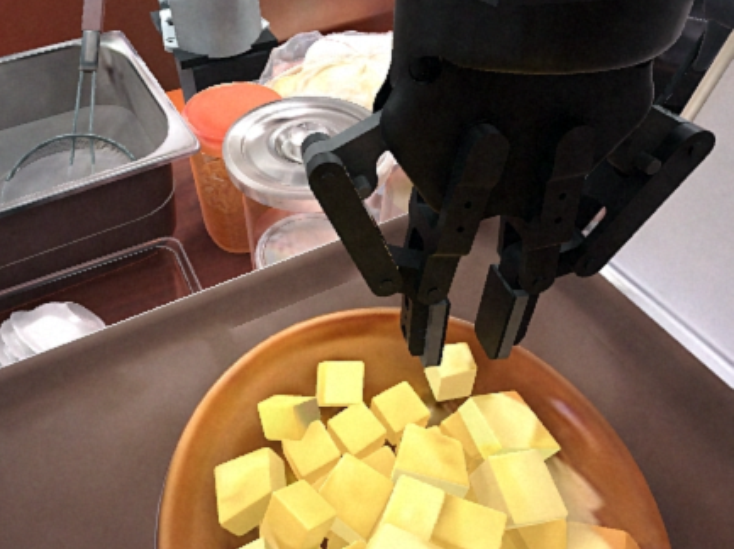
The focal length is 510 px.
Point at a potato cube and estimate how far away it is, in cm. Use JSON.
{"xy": [455, 361], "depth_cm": 22.9}
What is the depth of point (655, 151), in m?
0.168
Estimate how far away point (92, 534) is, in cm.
22.4
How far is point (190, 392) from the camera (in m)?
0.265
